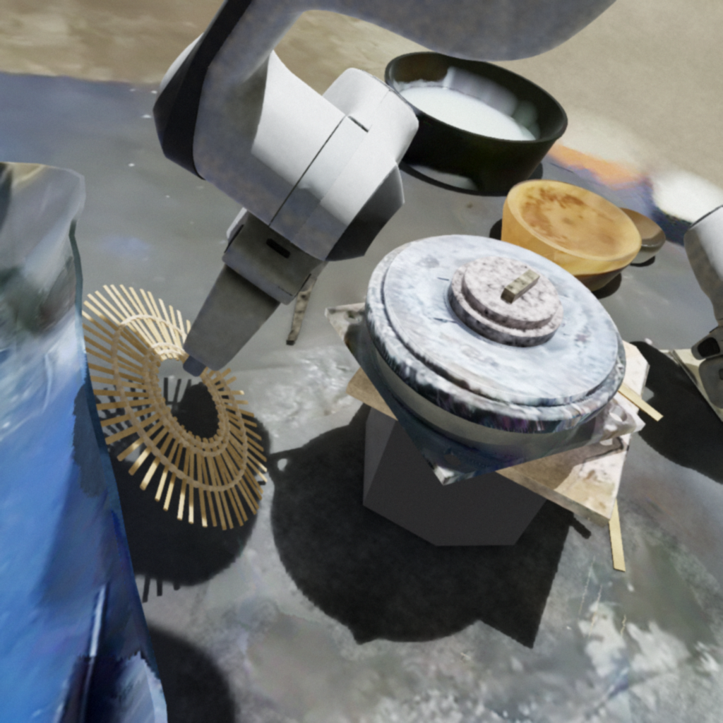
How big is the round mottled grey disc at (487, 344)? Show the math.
Physical size ≈ 23.0 cm
Opposite edges: (415, 240), (562, 451)
Size in the image = √((562 - 415)² + (451 - 240)²) = 257 px
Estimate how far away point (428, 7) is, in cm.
29.3
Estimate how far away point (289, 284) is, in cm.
53.1
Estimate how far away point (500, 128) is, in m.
1.394
